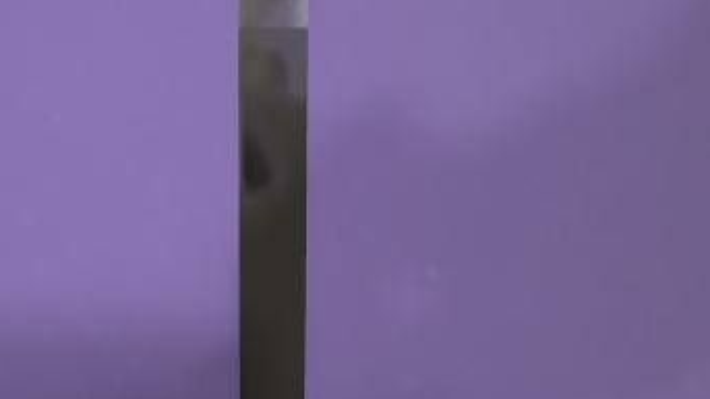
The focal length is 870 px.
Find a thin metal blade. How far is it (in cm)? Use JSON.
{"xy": [282, 15], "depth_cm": 15.5}
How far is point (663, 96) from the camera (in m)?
0.157
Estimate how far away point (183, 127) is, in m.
0.158
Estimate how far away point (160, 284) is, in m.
0.162
